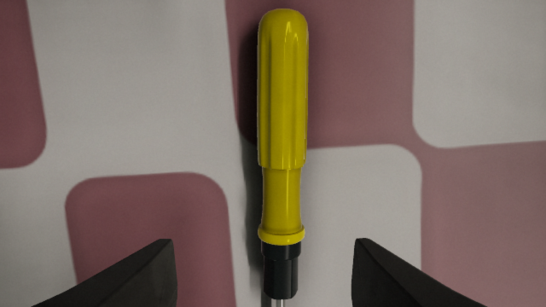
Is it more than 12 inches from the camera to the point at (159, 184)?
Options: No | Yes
No
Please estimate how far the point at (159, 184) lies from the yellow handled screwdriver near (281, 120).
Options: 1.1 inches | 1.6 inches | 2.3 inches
2.3 inches
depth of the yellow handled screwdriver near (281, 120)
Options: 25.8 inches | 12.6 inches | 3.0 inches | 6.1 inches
6.1 inches
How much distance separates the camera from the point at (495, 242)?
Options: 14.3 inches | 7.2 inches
7.2 inches
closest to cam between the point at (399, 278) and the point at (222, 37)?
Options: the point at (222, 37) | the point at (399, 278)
the point at (399, 278)
